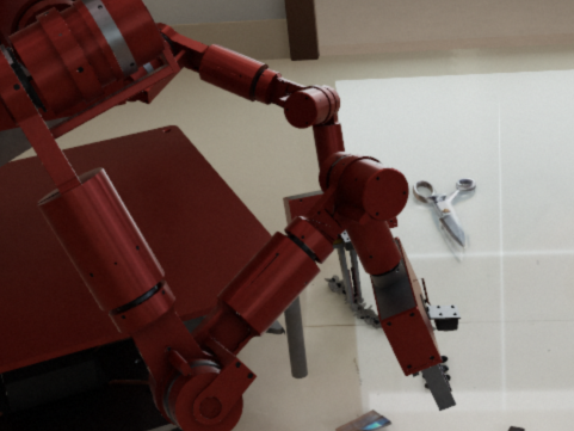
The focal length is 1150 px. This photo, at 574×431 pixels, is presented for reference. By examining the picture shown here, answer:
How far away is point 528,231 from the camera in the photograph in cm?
194.5

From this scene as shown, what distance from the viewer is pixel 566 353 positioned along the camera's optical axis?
1606 mm

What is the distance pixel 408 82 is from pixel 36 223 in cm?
131.6

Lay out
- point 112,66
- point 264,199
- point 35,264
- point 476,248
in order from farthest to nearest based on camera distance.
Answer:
point 264,199 → point 476,248 → point 35,264 → point 112,66

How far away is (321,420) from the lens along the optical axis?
5.012 ft

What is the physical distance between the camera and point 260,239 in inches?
55.79

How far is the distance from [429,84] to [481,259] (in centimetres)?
84.0

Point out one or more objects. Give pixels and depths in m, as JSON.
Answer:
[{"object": "steel scissors", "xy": [452, 221], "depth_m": 1.975}]

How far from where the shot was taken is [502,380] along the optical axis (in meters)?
1.566

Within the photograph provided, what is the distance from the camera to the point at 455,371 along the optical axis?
1.596m

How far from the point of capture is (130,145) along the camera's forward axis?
68.35 inches

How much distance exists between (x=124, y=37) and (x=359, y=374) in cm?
77.0

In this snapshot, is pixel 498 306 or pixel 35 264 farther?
pixel 498 306

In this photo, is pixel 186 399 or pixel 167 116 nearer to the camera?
pixel 186 399

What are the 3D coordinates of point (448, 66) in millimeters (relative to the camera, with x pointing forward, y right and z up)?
(2720, 382, 354)

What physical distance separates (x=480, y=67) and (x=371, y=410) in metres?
1.349

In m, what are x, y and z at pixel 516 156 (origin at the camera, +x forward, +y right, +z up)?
(2.220, 0.446, 0.114)

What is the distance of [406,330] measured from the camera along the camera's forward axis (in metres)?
1.185
